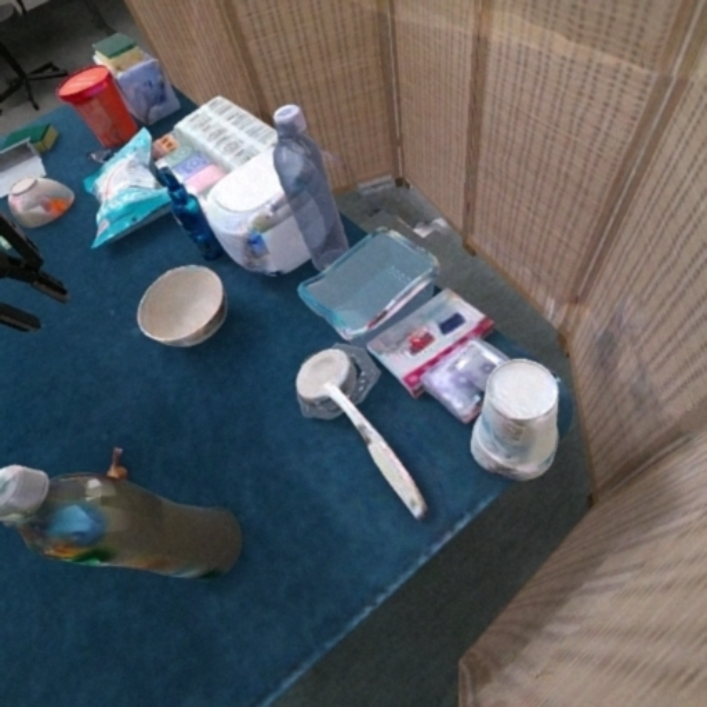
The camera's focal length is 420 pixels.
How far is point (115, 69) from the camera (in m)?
0.87
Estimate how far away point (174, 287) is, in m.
0.59
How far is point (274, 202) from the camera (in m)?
0.52
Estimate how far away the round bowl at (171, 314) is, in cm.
57.3
